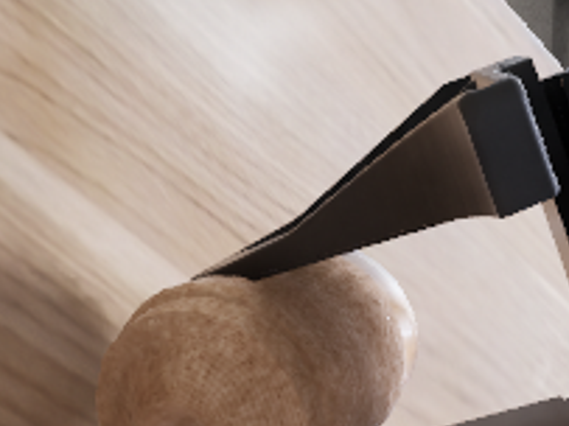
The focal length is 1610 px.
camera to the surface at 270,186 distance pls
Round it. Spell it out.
Forty-seven centimetres

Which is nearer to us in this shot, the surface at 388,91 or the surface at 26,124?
The surface at 26,124

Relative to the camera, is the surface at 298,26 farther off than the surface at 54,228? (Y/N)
Y

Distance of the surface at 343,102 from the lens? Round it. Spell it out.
Fifty-two centimetres

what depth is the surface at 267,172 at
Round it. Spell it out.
Forty-seven centimetres

